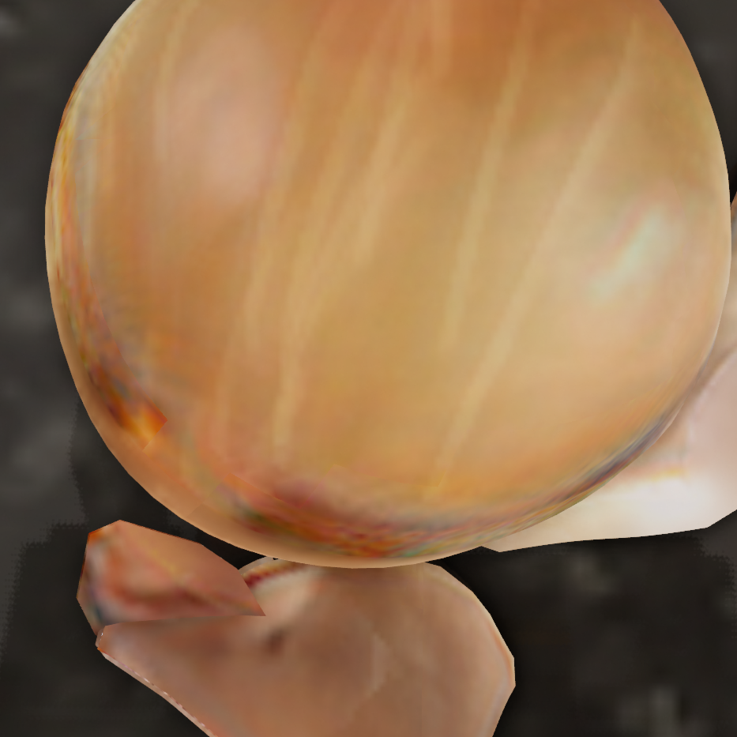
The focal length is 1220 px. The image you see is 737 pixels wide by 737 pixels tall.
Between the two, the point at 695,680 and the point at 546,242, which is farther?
the point at 695,680

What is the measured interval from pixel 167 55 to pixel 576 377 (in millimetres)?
35

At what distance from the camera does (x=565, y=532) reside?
0.400ft

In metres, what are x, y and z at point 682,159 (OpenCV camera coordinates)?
(0.022, -0.015, 0.084)

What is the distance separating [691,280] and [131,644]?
0.052 metres

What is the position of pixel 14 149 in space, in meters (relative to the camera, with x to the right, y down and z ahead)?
(-0.038, -0.024, 0.131)

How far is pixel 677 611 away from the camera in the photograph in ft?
0.415

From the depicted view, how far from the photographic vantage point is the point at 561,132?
0.078m

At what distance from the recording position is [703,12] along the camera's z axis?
0.131 metres

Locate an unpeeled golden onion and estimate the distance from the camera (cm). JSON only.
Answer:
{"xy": [312, 276], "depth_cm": 7.5}

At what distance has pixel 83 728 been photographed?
0.126m

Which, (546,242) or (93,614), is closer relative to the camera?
(546,242)

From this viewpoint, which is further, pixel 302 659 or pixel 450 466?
pixel 302 659

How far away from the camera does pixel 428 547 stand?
0.292 ft

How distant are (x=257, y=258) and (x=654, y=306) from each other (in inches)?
1.10

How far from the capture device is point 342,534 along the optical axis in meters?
0.085

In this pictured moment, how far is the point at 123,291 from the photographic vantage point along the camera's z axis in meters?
0.081
